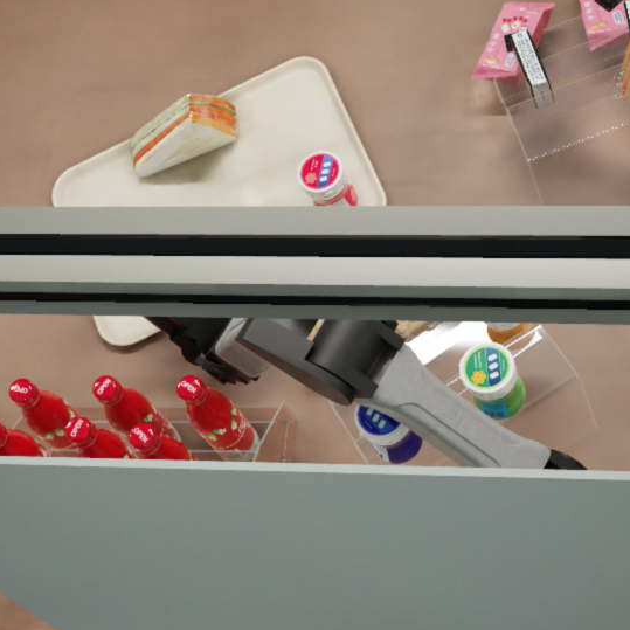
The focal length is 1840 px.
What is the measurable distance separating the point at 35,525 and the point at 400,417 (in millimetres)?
611

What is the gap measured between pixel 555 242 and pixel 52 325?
1504 millimetres

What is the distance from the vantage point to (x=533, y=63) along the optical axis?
2.038 m

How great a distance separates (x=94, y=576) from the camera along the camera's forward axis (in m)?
1.313

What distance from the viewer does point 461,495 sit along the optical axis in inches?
40.85

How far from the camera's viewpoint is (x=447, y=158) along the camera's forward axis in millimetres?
2187

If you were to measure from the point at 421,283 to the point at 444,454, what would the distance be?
39.64 inches

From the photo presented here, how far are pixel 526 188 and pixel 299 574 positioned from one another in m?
0.991

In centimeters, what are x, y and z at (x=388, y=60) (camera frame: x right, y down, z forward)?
(9.0, -31.3, 226.4)

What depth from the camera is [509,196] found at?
214.4cm

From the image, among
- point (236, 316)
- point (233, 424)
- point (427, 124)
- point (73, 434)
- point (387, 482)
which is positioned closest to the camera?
point (236, 316)

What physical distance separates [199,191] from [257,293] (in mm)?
1433

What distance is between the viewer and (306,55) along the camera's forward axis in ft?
7.539

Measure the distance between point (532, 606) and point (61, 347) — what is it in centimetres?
108.4

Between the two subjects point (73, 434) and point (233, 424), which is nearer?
point (73, 434)

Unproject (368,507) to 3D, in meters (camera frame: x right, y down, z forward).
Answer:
(0.032, 0.113, 1.081)

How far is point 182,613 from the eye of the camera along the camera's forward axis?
4.549 ft

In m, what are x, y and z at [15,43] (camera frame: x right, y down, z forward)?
(-0.395, -0.358, 2.426)

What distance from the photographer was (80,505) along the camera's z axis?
1146 mm

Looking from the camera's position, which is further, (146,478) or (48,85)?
(48,85)

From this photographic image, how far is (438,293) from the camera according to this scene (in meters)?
0.807

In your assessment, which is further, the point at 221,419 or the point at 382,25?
the point at 382,25

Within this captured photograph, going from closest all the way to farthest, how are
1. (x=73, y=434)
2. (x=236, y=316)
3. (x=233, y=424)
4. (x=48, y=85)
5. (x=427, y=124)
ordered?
(x=236, y=316) → (x=73, y=434) → (x=233, y=424) → (x=427, y=124) → (x=48, y=85)
